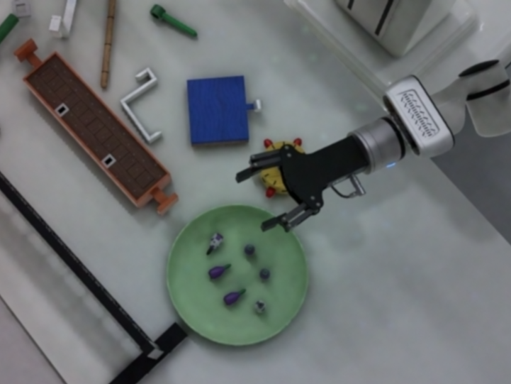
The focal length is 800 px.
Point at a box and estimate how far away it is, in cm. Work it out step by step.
Pixel: (221, 109)
Endpoints: (189, 113), (262, 107)
Apparent span = √((262 - 189)² + (113 - 107)²) = 73 px
Physical span ≈ 10.6 cm
Depth = focal length × physical span / apparent span = 800 × 10.6 / 73 = 116.2 cm
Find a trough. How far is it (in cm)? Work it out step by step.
Pixel: (107, 151)
Endpoints: (21, 45), (170, 208)
Apparent span = √((170 - 21)² + (208 - 45)²) = 221 px
Physical span ≈ 32.9 cm
Depth = focal length × physical span / apparent span = 800 × 32.9 / 221 = 119.1 cm
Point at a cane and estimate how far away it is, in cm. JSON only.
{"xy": [108, 39], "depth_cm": 120.5}
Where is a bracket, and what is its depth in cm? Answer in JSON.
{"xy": [123, 102], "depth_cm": 117.8}
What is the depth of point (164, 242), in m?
1.145
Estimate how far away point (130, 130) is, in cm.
118.4
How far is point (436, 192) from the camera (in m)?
1.143
